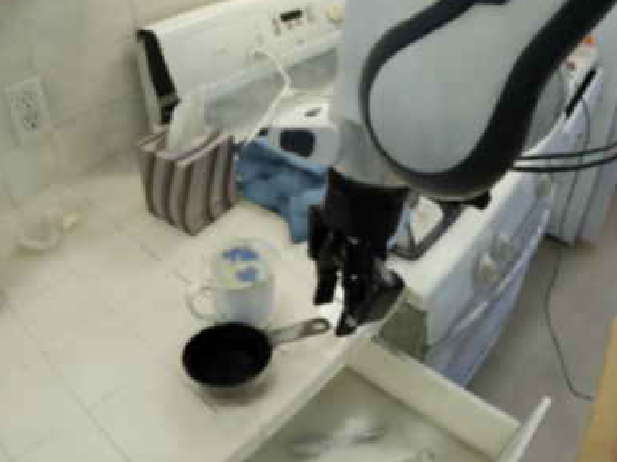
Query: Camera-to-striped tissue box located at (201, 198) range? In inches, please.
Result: 29 inches
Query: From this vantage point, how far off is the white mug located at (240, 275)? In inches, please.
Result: 25 inches
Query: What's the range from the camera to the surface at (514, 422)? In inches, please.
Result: 23 inches
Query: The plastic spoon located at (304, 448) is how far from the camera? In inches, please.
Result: 26 inches
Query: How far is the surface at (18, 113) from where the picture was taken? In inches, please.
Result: 28 inches
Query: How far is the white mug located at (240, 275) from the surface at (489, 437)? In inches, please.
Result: 16 inches
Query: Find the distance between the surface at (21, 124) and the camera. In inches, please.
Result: 29 inches
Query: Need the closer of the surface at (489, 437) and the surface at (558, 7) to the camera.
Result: the surface at (558, 7)
